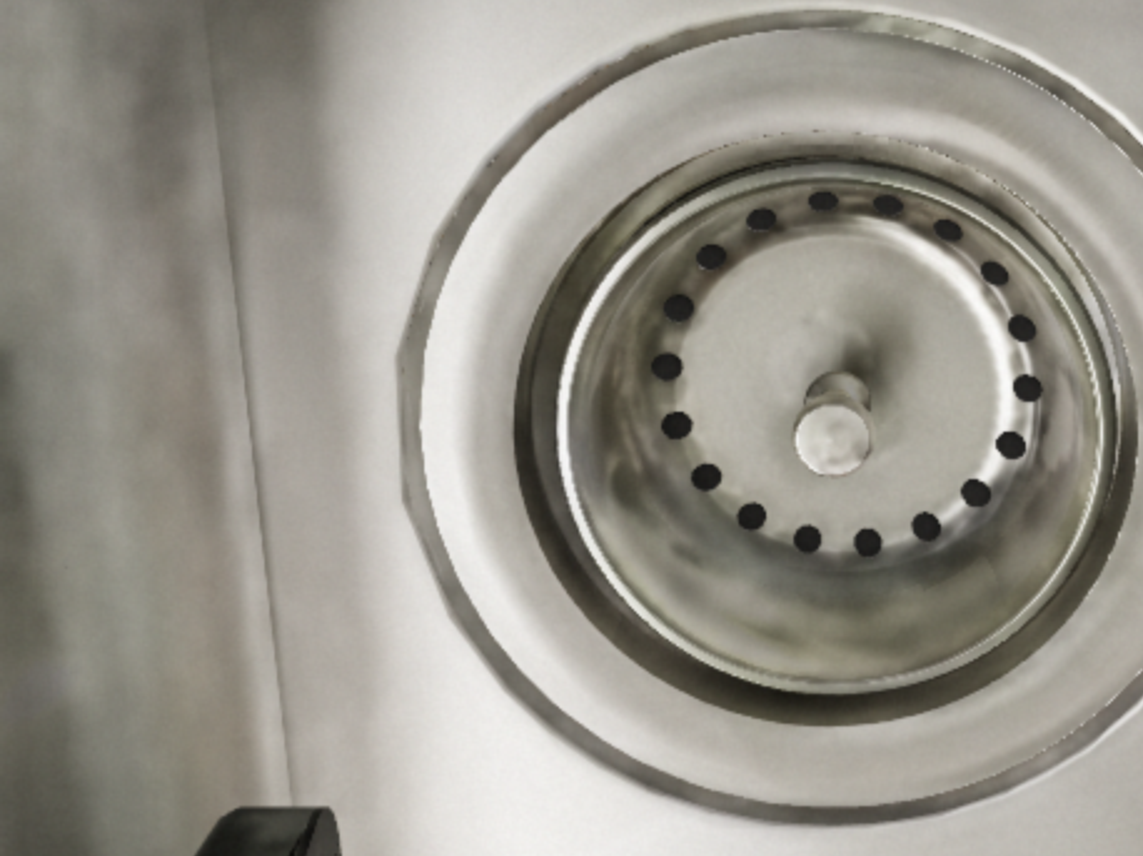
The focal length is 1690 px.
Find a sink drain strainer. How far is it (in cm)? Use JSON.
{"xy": [802, 512], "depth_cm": 26.6}
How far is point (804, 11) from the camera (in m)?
0.21
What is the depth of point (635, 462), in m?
0.26
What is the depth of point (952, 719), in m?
0.25
